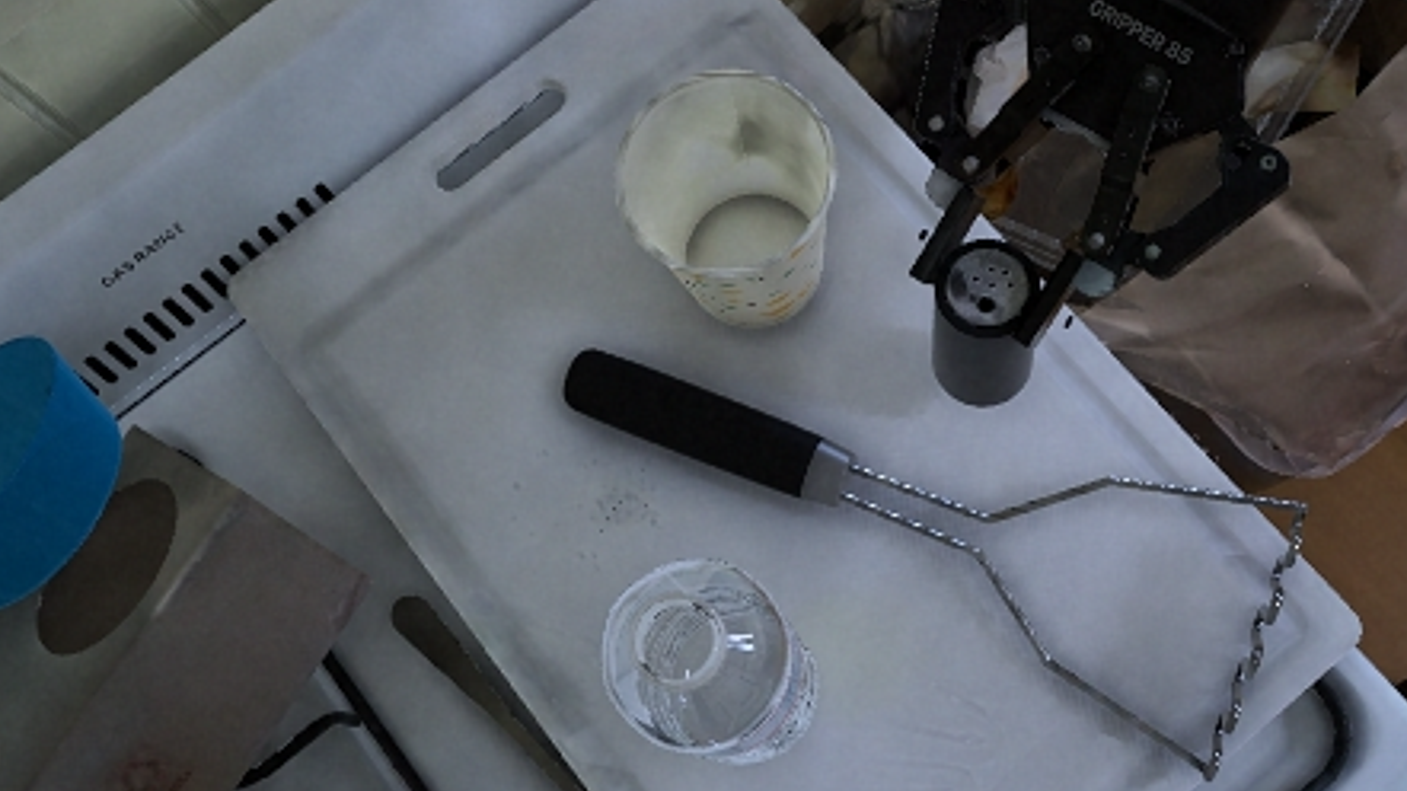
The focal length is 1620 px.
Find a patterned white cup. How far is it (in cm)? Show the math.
Position in the image: (725, 154)
Endpoints: (666, 264), (819, 111)
Size in pixels = sqrt((819 - 666)^2 + (264 - 111)^2) = 216 px
Actual size: about 8.4 cm
Distance from the camera = focal length * actual size / size in pixels = 1620 * 8.4 / 216 = 63.0 cm
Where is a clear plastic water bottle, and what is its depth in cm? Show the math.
Position in the image: (764, 703)
Endpoints: (631, 724), (781, 615)
Size in pixels = sqrt((781 - 631)^2 + (724 - 615)^2) = 185 px
Actual size: about 5.9 cm
Distance from the camera = focal length * actual size / size in pixels = 1620 * 5.9 / 185 = 51.7 cm
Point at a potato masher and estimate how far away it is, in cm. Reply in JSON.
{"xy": [821, 467], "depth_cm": 67.1}
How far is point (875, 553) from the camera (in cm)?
68.7
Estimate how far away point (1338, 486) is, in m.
1.622
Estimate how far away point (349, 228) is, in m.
0.757
